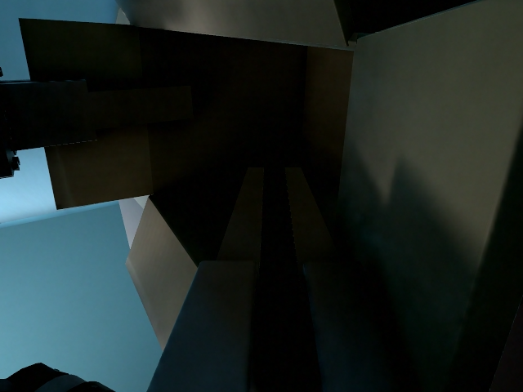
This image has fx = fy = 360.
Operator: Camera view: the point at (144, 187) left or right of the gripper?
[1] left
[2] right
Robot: [1]
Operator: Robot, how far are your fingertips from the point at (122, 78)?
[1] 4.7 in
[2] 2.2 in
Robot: [1]
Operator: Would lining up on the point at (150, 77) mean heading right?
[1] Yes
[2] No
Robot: [2]
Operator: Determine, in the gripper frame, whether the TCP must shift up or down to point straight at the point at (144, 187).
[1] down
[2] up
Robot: [1]
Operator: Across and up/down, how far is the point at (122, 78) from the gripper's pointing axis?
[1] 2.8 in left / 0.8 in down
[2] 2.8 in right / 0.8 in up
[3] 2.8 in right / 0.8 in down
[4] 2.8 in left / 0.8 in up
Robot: [4]
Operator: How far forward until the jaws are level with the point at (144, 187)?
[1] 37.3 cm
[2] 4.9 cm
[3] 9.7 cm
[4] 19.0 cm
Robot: [3]
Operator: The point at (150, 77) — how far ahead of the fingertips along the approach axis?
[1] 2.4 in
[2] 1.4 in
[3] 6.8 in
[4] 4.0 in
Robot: [4]
